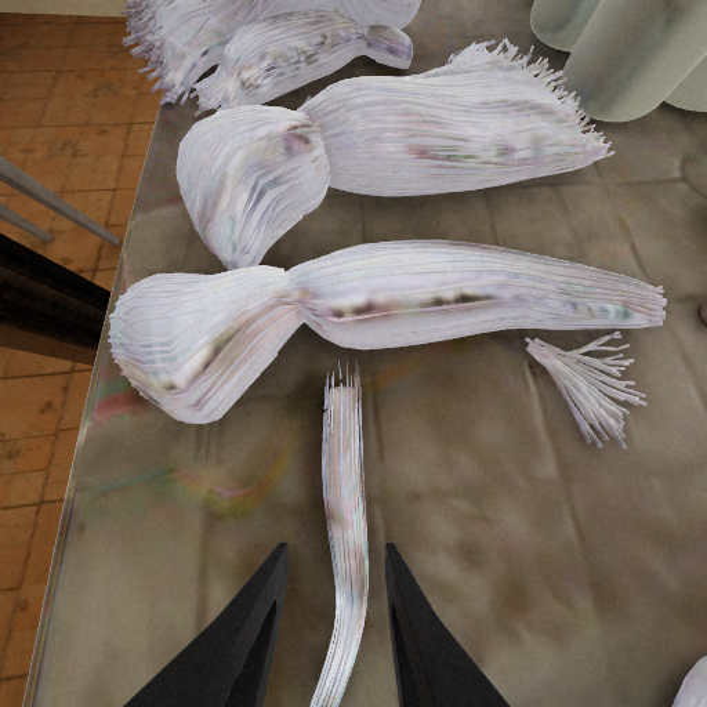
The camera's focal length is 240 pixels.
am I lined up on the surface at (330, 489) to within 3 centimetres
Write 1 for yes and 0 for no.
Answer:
1
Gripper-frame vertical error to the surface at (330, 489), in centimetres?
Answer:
The up/down offset of the surface at (330, 489) from the tool axis, in the tool frame, is 1.7 centimetres up.
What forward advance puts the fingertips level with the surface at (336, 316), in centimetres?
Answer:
Roughly 2.5 centimetres.
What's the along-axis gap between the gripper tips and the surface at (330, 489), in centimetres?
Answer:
Approx. 1.4 centimetres.
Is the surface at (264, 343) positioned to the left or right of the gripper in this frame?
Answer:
It's left for the surface at (264, 343).
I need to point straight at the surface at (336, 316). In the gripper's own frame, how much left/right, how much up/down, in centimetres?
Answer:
The gripper should go 0.1 centimetres to the left and 9.0 centimetres up.
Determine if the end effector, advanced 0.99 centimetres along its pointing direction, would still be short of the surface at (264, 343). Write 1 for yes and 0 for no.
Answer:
1
